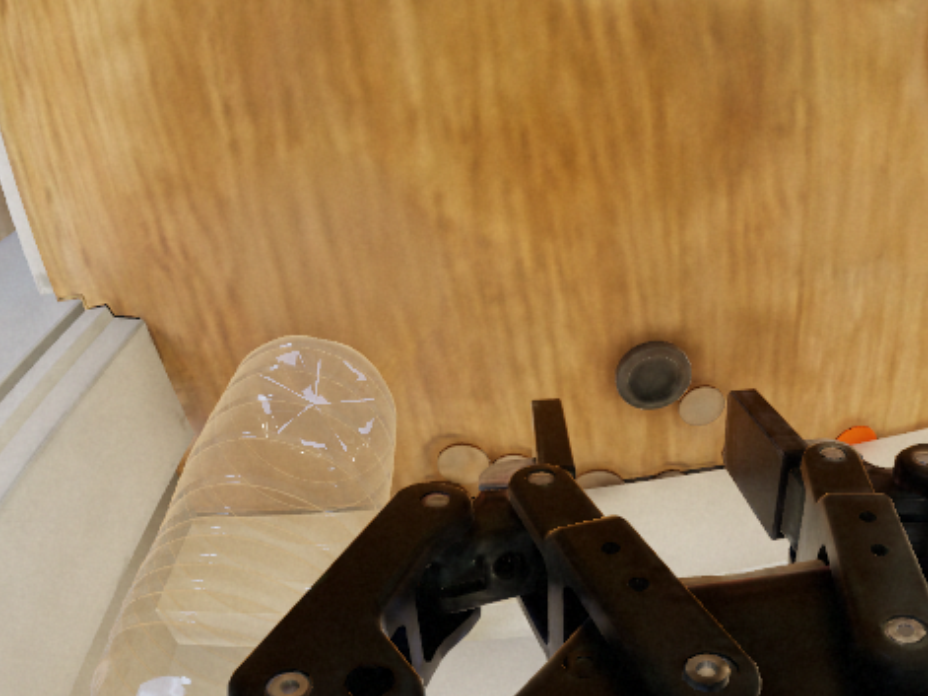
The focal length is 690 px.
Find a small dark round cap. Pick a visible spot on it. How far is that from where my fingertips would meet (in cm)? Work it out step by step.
Where the fingertips would meet: at (643, 428), depth ~ 16.9 cm
Small dark round cap: at (647, 373), depth ~ 24.0 cm
Ahead = object depth - fingertip depth = 24.0 - 16.9 = 7.1 cm
Right of the fingertips ~ 1.3 cm
Down from the fingertips ~ -0.6 cm
Straight-line distance = sqrt(ahead**2 + right**2 + down**2) = sqrt(7.1**2 + 1.3**2 + (-0.6)**2) = 7.2 cm
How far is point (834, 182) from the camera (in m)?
0.214
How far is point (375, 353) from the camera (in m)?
0.237
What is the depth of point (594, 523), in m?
0.098
